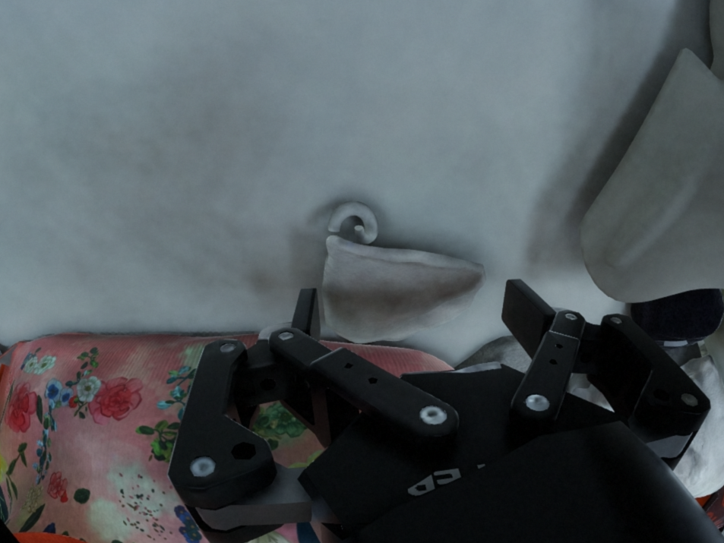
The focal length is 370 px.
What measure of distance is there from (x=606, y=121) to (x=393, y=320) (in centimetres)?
14.0

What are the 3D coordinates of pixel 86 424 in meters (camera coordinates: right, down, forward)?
(-0.144, 0.079, 0.143)

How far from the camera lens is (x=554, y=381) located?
81mm

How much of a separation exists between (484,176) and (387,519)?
13.7 cm

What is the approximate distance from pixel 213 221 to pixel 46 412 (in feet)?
0.542

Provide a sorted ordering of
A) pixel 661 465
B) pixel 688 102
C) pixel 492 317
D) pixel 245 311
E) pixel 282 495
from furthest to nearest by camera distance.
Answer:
1. pixel 492 317
2. pixel 245 311
3. pixel 688 102
4. pixel 282 495
5. pixel 661 465

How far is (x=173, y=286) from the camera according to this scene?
0.185 m

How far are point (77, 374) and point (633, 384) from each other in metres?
0.275

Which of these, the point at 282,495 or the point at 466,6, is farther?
the point at 466,6

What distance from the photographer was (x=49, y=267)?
16.4 centimetres

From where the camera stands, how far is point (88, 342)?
20.2cm

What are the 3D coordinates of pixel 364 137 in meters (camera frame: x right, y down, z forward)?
(0.001, -0.049, 0.131)

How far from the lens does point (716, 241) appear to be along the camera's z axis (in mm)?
105

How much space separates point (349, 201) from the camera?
14.7 cm

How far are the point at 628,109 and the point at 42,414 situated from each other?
35.1cm

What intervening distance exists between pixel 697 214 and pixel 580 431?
0.128 meters

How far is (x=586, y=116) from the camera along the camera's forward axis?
12.4cm

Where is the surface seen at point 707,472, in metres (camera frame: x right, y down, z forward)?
(0.258, 0.151, 0.159)

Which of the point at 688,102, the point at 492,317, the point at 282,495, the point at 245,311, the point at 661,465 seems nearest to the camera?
the point at 661,465

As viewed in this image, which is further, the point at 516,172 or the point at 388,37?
the point at 516,172

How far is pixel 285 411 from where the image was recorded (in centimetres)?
17.5

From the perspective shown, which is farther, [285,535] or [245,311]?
[245,311]

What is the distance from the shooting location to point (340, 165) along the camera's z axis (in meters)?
0.139
